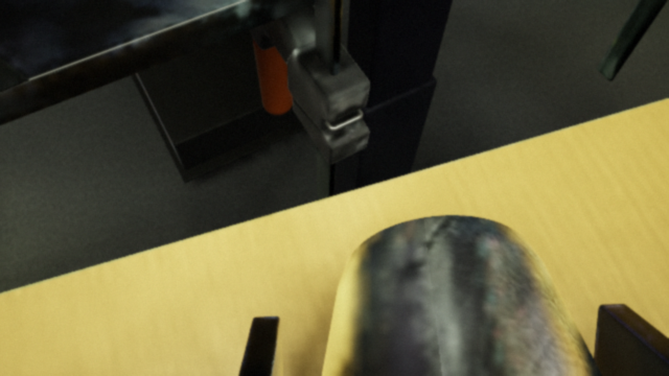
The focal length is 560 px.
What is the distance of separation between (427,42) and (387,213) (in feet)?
0.937

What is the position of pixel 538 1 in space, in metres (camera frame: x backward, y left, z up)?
(-1.305, -0.477, 0.435)

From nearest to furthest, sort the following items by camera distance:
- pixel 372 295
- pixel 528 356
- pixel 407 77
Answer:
pixel 528 356
pixel 372 295
pixel 407 77

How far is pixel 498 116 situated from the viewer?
114.4 centimetres

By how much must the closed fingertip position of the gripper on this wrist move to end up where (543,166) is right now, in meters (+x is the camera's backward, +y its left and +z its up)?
(-0.059, -0.056, 0.048)

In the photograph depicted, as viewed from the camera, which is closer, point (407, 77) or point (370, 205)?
point (370, 205)

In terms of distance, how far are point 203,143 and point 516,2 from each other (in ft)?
2.660

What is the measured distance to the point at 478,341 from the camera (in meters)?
0.119

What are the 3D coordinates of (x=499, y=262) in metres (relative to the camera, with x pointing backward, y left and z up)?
(-0.137, -0.040, -0.018)

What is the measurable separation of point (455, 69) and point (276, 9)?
102.7cm

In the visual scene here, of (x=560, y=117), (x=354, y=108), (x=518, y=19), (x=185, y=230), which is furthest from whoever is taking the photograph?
(x=518, y=19)

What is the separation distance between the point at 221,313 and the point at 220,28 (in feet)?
0.366

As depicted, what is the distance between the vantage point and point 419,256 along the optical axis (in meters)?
0.140

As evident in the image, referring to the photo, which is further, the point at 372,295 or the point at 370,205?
the point at 370,205

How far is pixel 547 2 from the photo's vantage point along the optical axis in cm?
130.4

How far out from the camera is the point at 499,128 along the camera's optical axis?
1.129m

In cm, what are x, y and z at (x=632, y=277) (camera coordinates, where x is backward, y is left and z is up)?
(-20.3, -10.8, -3.2)

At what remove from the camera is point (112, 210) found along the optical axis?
1026 millimetres

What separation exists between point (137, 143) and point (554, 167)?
3.265 feet

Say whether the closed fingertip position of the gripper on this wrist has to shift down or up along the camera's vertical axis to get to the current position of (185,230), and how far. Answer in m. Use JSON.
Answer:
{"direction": "down", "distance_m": 0.037}

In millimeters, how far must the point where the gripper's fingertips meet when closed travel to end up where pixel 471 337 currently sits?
47

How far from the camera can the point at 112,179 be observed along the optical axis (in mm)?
1057

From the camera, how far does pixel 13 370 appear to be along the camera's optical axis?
18.4 cm

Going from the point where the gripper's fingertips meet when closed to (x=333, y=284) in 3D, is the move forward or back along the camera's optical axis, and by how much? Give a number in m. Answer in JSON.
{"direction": "forward", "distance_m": 0.034}

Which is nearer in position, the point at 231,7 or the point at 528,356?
the point at 528,356

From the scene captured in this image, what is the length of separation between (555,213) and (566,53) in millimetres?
1140

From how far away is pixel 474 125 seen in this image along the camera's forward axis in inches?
44.55
